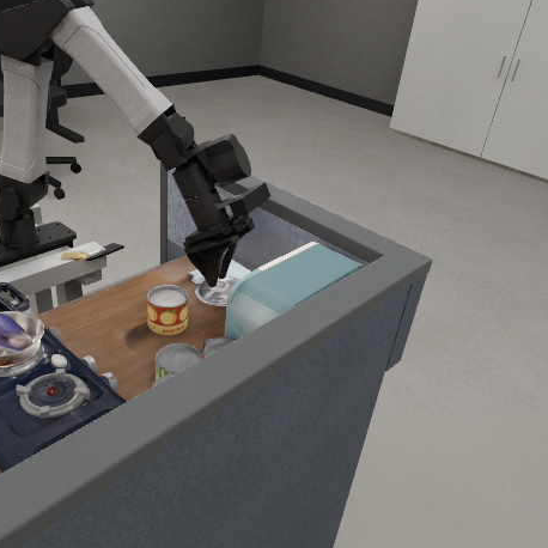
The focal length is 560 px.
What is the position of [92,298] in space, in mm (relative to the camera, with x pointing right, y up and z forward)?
(-308, -42, 940)

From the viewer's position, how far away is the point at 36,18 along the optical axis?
0.786m

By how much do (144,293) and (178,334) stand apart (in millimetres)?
131

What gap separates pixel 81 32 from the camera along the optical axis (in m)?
0.803

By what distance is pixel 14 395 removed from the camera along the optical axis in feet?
2.221

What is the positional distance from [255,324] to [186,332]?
0.638 feet

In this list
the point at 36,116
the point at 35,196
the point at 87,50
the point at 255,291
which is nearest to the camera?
the point at 255,291

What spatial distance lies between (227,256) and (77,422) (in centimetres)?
42.0

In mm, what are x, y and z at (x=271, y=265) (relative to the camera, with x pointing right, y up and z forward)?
(-5, 13, 800)

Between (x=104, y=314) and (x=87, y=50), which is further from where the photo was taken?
(x=104, y=314)

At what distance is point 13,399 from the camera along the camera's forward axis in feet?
2.203

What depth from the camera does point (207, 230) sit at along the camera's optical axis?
909 mm

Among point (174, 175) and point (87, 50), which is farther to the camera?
point (174, 175)

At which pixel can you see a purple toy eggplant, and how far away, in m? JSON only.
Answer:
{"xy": [1, 329], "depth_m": 0.709}

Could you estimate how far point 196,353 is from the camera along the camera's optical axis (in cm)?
77.5

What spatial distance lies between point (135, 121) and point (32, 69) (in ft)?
0.541

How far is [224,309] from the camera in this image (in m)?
0.957

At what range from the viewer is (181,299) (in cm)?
88.6
